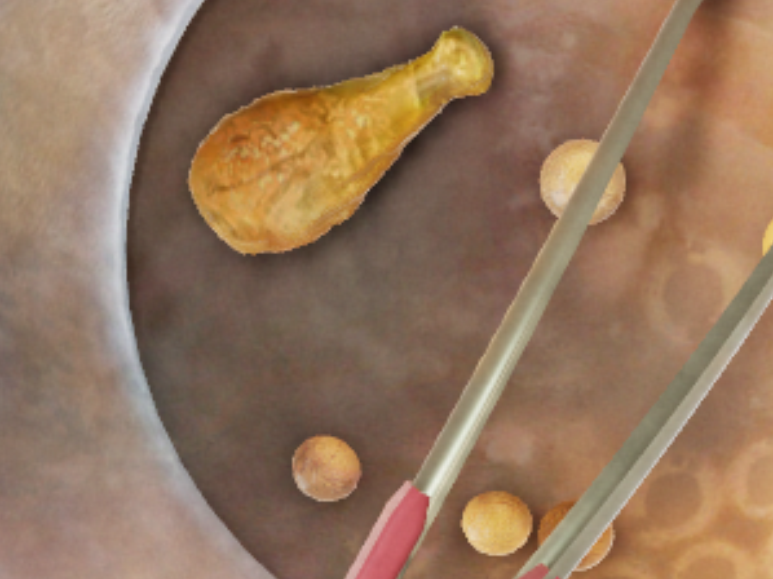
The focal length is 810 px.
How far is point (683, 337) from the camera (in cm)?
26.8
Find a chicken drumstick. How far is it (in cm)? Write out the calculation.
Pixel: (293, 197)
Edge pixels: (201, 215), (490, 59)
Apparent size = √((490 - 201)² + (215 - 59)²) = 328 px
True size ≈ 10.3 cm
Depth = focal length × true size / apparent size = 810 × 10.3 / 328 = 25.4 cm
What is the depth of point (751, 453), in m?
0.275
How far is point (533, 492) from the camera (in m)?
0.285
